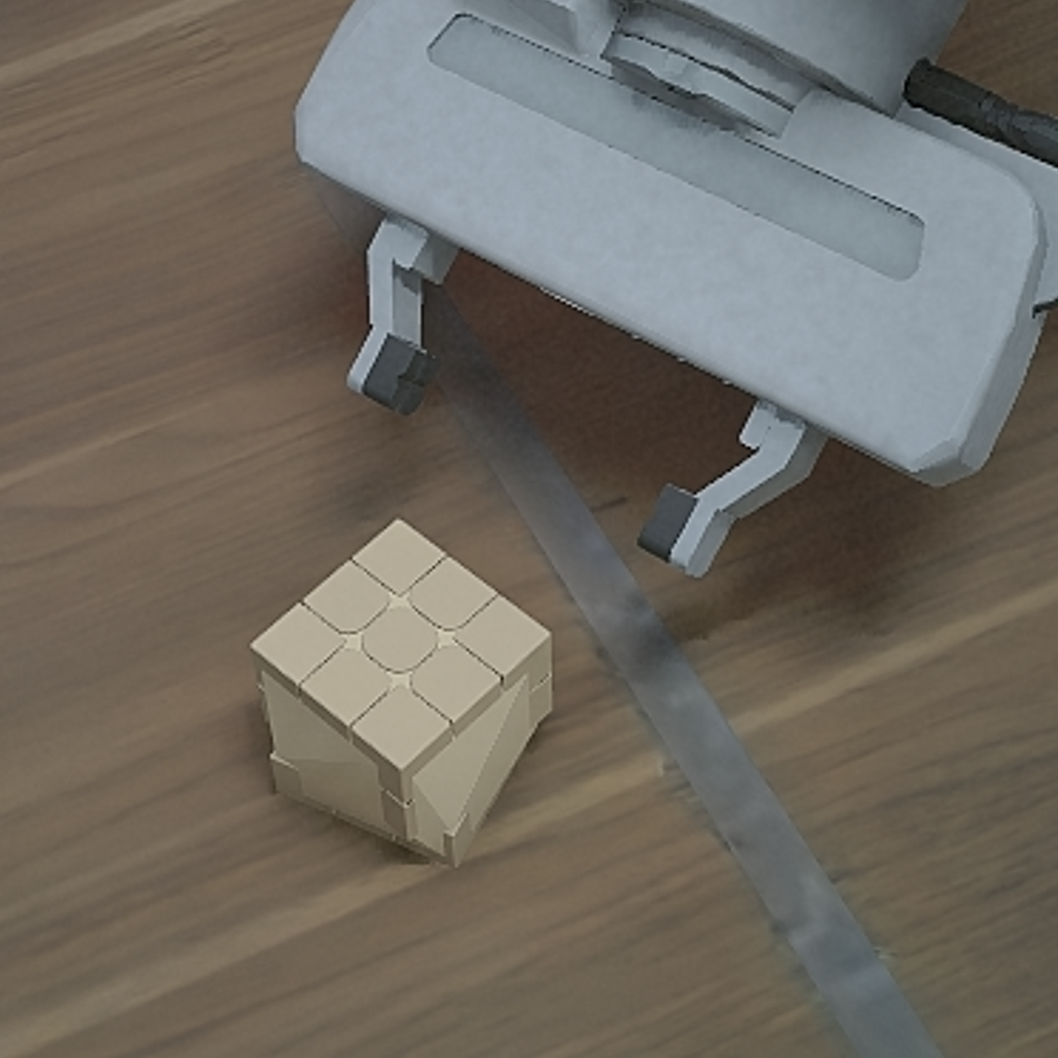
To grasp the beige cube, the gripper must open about 74mm.
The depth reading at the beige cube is 628mm.
